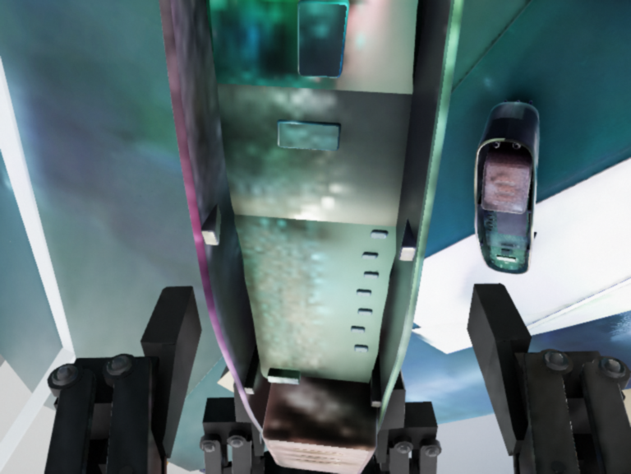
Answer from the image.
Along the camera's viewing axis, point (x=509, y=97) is 36.8 cm out.
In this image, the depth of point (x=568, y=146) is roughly 38.4 cm.
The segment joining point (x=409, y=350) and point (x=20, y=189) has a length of 62.4 cm.
